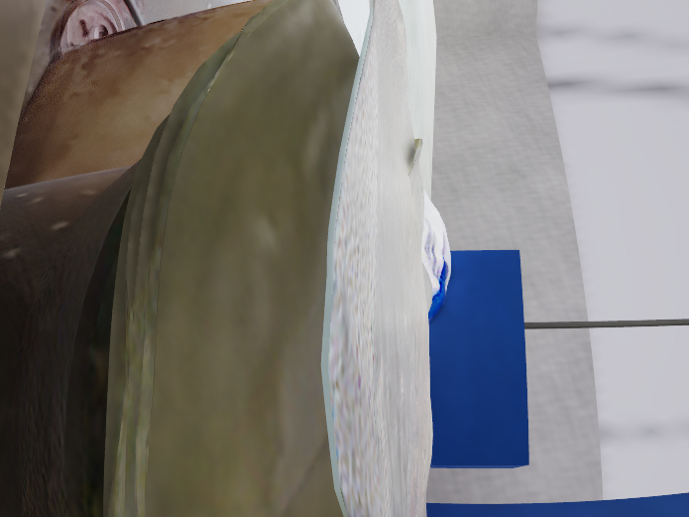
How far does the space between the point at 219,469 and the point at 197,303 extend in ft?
0.135

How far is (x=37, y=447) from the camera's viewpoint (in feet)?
0.518

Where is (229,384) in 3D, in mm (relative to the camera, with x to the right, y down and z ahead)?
(-30, 31, 128)

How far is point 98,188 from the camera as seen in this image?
25.9 cm

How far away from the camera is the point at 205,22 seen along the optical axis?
0.893m

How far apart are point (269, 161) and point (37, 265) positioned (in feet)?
0.468

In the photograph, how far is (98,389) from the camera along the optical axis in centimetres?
15.0

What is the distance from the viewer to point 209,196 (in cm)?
13.2

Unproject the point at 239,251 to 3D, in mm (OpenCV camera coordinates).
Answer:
(-28, -2, 137)

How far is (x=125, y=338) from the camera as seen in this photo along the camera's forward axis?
0.420 ft

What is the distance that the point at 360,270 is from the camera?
0.073 m

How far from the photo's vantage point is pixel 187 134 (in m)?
0.134

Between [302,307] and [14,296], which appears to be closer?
[302,307]

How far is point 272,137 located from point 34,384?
0.127 metres

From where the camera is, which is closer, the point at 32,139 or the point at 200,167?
the point at 200,167

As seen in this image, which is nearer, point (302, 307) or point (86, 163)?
point (302, 307)

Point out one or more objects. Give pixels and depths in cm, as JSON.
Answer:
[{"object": "crepe", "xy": [365, 321], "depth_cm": 7.5}]
